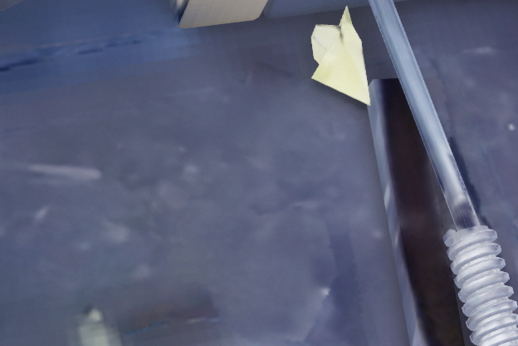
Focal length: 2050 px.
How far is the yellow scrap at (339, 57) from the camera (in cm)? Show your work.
Actual span ≈ 1.3 cm
Edge pixels: (317, 61), (363, 54)
Span in pixels = √((363 - 317)² + (61 - 54)²) = 47 px
Depth = focal length × actual span / span in pixels = 2050 × 1.3 / 47 = 56.7 cm
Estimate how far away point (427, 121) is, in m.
0.520
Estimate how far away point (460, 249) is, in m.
0.507
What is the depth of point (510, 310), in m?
0.504
